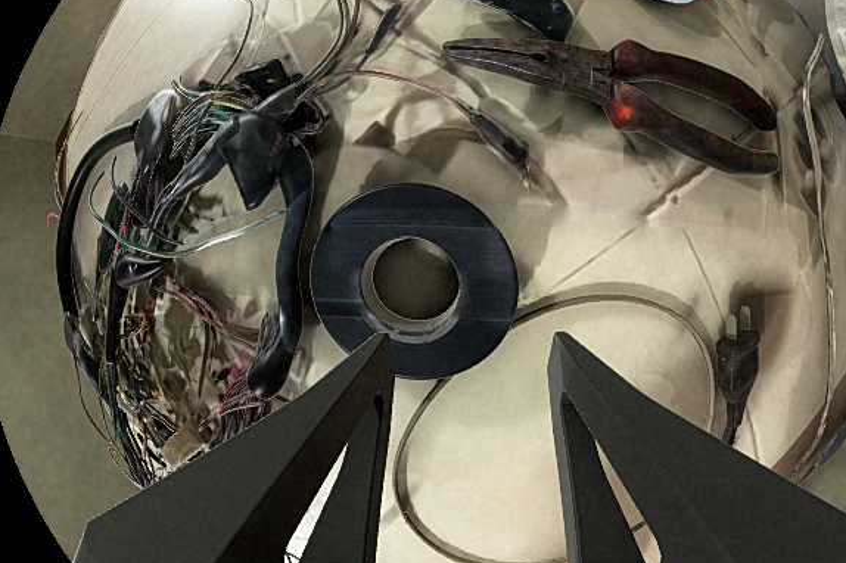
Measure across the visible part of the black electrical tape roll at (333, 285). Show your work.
Real size ~ 7.5 cm
Edge pixels: (320, 234), (511, 326)
Apparent size = sqrt((511 - 320)**2 + (326 - 234)**2) = 212 px
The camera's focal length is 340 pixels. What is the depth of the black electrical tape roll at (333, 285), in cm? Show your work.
Distance from the camera = focal length * real size / apparent size = 340 * 7.5 / 212 = 12.0 cm
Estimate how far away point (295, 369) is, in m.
0.14
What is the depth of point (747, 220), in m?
0.13
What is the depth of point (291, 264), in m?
0.12
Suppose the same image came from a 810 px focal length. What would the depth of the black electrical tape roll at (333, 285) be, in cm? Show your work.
Distance from the camera = focal length * real size / apparent size = 810 * 7.5 / 212 = 28.7 cm
